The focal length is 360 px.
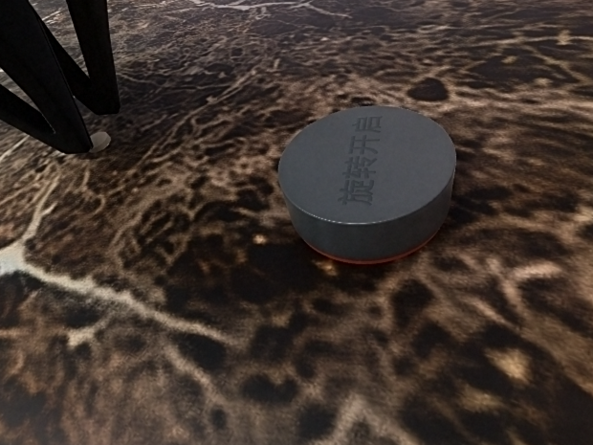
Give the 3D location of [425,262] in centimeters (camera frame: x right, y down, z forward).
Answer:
(3.6, 1.1, 9.8)

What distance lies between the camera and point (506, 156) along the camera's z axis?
116 millimetres

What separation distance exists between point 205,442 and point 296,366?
0.087 feet

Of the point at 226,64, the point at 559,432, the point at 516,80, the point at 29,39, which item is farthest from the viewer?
the point at 226,64

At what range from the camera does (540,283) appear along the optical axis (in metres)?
0.088

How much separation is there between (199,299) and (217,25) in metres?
0.212

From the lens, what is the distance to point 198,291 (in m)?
0.108

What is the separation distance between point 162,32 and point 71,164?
0.467 ft

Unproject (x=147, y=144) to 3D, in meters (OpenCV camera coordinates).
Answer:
(-0.069, -0.036, 0.167)

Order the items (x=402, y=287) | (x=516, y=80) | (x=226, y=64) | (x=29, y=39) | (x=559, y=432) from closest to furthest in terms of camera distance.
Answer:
(x=559, y=432) < (x=402, y=287) < (x=29, y=39) < (x=516, y=80) < (x=226, y=64)

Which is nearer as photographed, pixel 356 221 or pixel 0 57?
pixel 356 221

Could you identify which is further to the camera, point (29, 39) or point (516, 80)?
point (516, 80)

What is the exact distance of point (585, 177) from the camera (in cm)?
10.4

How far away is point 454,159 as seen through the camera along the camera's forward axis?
0.094 m

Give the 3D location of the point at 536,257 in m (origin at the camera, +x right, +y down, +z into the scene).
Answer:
(0.062, 0.009, 0.092)

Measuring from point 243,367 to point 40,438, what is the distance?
0.177 feet

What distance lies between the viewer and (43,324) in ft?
0.369

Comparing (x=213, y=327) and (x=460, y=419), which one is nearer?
(x=460, y=419)

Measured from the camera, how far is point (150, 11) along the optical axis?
0.977 ft

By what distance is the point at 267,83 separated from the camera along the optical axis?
7.07 inches

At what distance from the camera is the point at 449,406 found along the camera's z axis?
7.5 centimetres

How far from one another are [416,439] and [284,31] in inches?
8.55

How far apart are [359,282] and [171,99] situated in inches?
5.89
